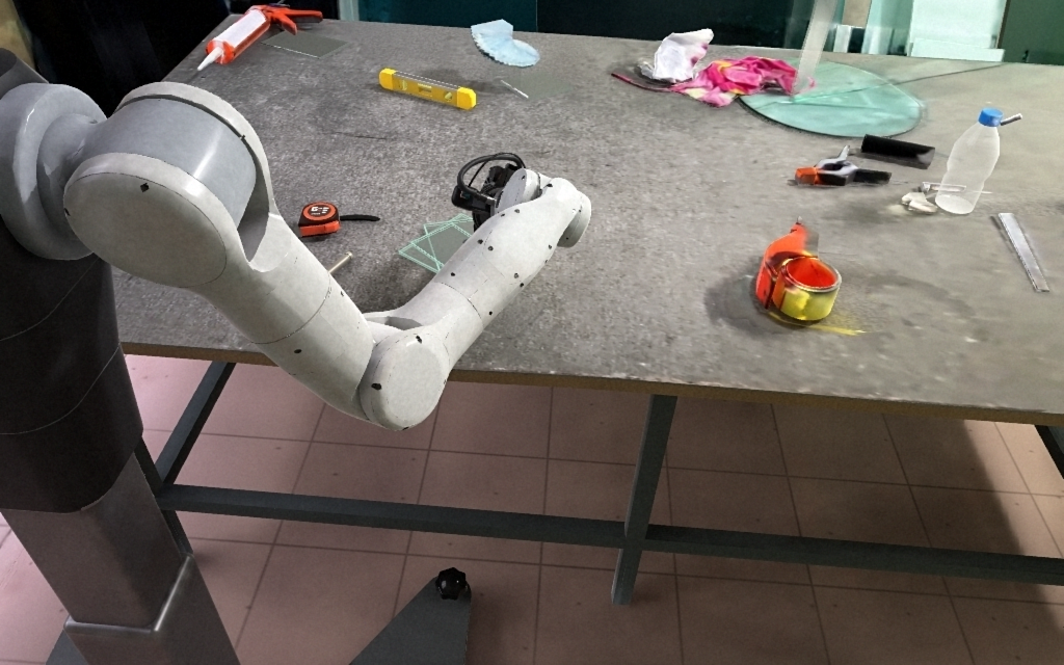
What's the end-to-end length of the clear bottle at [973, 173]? Looks like 0.16 m.
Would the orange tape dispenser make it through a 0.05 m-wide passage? No
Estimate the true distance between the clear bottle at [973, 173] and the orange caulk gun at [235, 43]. I'd say 1.56 m.
